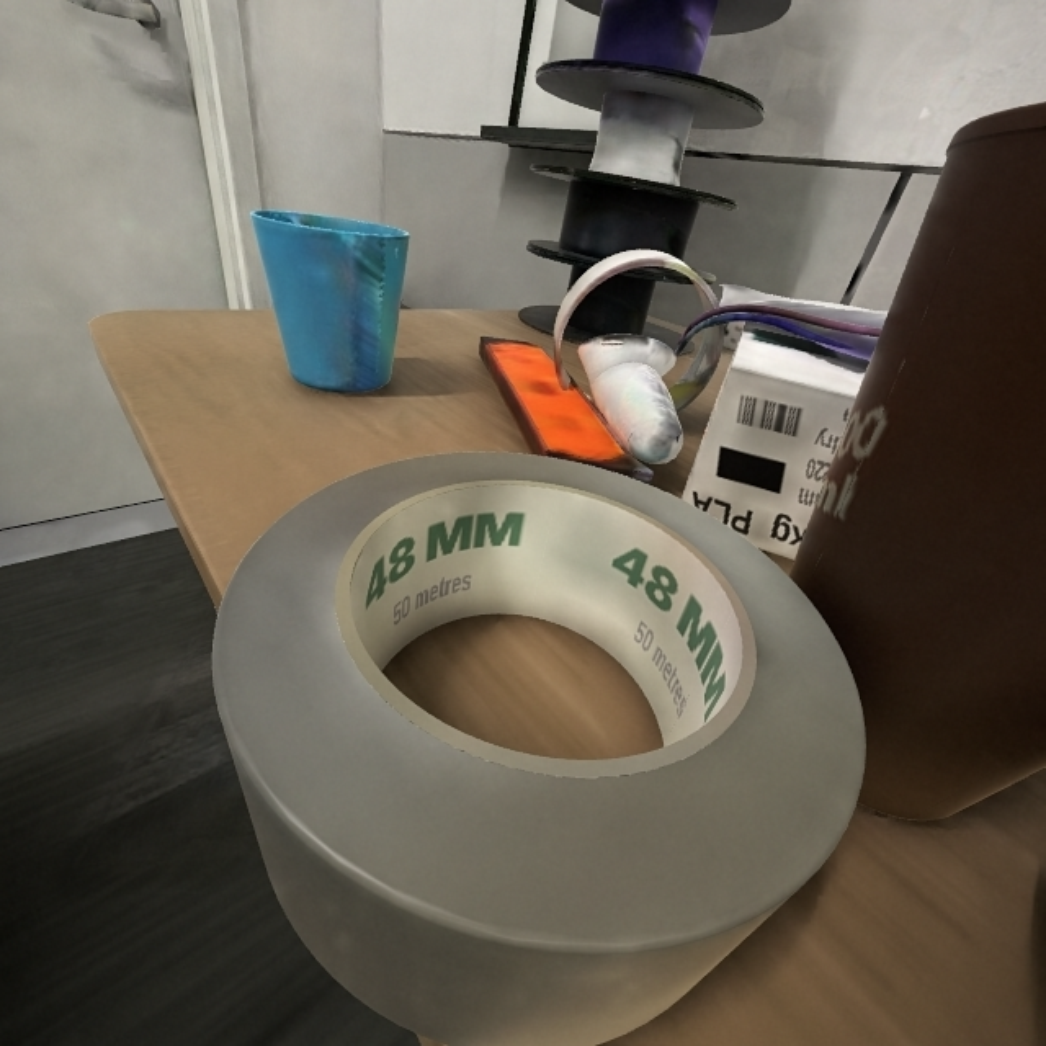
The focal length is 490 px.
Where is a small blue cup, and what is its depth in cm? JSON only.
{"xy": [319, 324], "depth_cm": 25.6}
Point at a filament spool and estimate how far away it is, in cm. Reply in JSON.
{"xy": [630, 223], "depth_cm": 44.4}
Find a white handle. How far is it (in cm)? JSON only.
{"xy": [639, 391], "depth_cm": 23.5}
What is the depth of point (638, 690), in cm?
13.7
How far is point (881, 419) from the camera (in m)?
0.092
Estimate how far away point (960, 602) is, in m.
0.084
